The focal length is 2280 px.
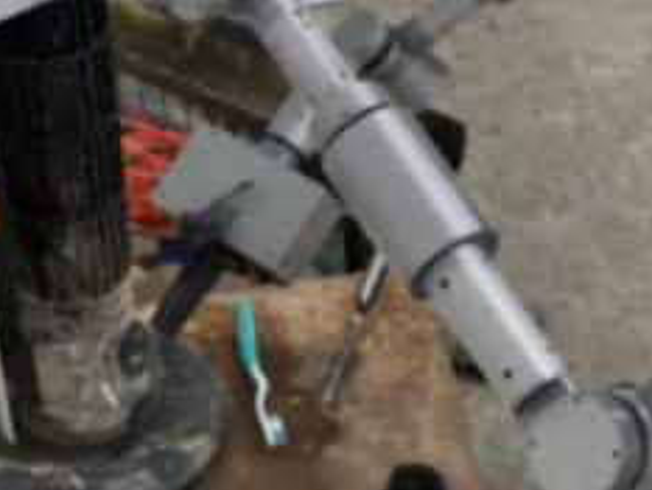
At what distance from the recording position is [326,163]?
1274 millimetres

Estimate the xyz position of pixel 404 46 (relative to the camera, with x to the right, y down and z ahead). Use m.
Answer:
(0.068, -0.174, 1.993)

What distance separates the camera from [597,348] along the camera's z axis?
3.081 meters

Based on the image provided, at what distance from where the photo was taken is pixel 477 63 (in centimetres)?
360.7

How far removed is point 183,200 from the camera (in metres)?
1.976

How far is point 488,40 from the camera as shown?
3653 mm

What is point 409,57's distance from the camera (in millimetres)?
1998

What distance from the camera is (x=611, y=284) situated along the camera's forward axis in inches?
125.25

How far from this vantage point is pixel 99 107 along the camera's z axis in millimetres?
1712

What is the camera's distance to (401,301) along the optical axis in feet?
6.686

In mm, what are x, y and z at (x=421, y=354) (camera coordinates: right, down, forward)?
(83, 95, 1983)

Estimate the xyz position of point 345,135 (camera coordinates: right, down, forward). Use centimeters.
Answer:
(1.1, -6.0, 126.0)
